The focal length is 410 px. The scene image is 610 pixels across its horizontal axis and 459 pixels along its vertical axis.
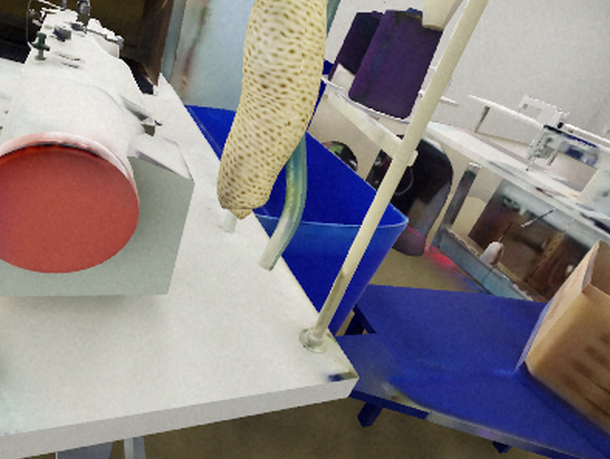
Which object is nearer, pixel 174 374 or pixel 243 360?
pixel 174 374

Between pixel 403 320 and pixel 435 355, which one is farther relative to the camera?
pixel 403 320

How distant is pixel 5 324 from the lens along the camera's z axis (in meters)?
0.43

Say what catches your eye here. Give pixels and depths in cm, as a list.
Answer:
- red sewing machine handwheel (70, 219): 33.9 cm
- purple thread cone (395, 37): 46.7 cm
- open brown cardboard box (598, 348): 120.1 cm

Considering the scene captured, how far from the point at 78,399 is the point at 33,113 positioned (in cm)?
28.2

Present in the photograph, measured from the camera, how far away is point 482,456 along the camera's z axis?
1542 millimetres

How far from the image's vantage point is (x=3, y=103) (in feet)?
2.83

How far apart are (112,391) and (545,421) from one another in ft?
4.11

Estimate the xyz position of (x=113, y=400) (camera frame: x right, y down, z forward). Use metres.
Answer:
(-0.200, 0.171, 0.411)

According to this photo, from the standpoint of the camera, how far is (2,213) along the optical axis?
12.27 inches

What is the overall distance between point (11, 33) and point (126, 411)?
4.154 ft

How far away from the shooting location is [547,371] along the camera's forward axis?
1.30 metres

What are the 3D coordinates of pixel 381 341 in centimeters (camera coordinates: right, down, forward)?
(21.4, 32.6, 127.6)

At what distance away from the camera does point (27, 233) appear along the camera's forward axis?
0.33m

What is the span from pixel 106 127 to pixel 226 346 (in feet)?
0.99

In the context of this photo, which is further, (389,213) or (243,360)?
(389,213)

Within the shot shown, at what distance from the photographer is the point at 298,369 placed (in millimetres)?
538

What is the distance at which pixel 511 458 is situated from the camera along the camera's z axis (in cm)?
158.7
